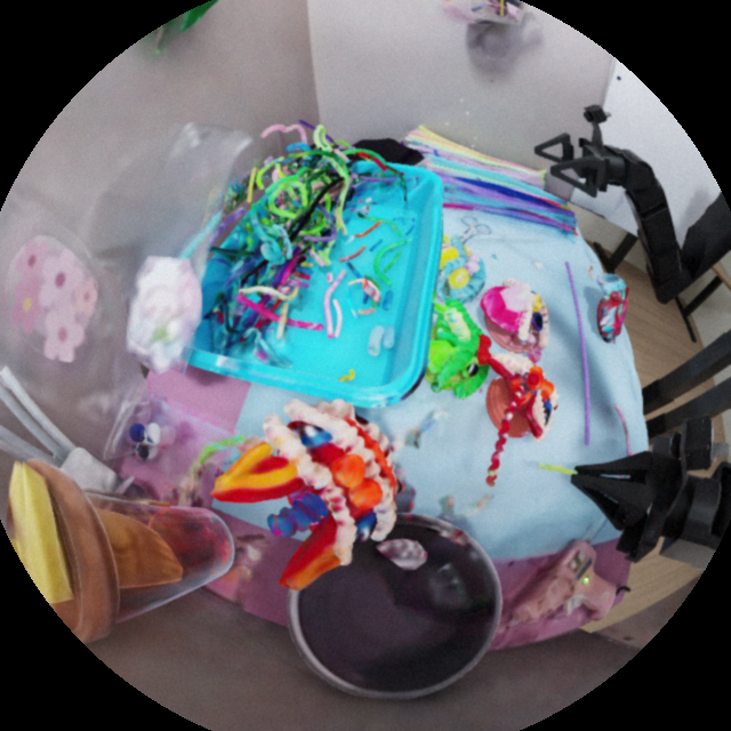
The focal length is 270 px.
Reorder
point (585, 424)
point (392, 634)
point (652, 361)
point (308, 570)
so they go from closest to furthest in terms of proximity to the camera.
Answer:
point (308, 570) → point (392, 634) → point (585, 424) → point (652, 361)

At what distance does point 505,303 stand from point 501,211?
0.239m

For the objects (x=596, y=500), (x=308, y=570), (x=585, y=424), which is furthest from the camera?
(x=585, y=424)

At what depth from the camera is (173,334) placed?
17.3 cm

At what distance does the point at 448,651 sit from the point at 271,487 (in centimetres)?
18.6

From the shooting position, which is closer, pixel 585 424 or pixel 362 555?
pixel 362 555

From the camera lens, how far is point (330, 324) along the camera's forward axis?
27.0cm

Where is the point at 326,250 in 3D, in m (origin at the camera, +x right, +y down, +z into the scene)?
(-0.047, -0.136, 0.302)

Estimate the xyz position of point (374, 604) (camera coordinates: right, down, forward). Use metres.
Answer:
(0.007, 0.185, 0.154)

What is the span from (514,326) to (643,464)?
0.181 metres

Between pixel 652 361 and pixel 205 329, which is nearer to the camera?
pixel 205 329

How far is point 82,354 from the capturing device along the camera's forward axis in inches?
6.39

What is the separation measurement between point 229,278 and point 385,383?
0.204 m

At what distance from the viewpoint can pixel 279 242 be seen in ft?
0.949

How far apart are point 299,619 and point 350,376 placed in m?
0.206

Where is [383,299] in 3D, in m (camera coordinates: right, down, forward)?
(0.020, -0.072, 0.295)

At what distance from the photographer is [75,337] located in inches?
5.93

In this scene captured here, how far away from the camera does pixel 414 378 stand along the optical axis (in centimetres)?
18.6

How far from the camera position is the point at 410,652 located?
0.400 ft

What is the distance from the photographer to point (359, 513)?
0.124m

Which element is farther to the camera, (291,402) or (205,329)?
(205,329)

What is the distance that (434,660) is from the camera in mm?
110

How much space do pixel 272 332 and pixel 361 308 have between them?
0.098 metres
